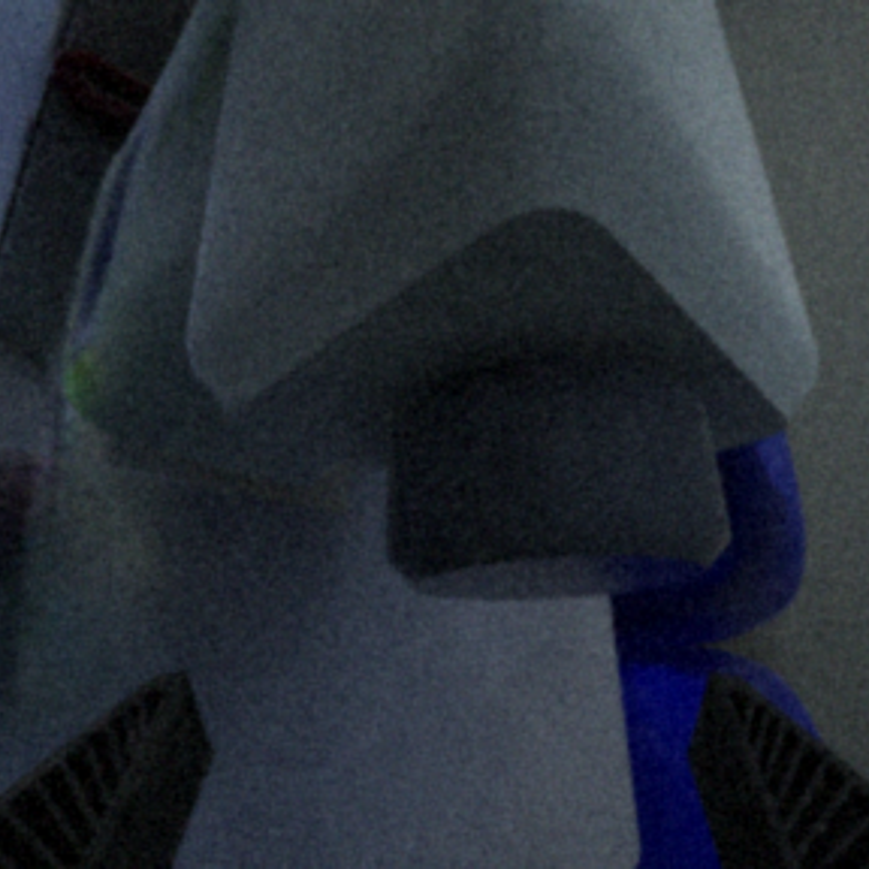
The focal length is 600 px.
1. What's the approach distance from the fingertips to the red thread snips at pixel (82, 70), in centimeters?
21.8 cm
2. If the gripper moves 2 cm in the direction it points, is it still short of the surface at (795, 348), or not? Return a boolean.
true
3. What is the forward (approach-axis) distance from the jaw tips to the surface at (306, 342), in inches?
0.6 in
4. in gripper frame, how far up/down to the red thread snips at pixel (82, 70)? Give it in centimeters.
10.8 cm up
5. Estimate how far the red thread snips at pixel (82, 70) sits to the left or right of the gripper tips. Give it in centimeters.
17.5 cm left
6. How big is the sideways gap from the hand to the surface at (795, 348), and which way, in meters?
0.078 m right
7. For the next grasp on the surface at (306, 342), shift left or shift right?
left
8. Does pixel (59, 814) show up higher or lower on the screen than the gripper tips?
lower
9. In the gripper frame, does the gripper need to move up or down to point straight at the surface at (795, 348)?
up
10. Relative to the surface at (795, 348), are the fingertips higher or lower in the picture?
lower
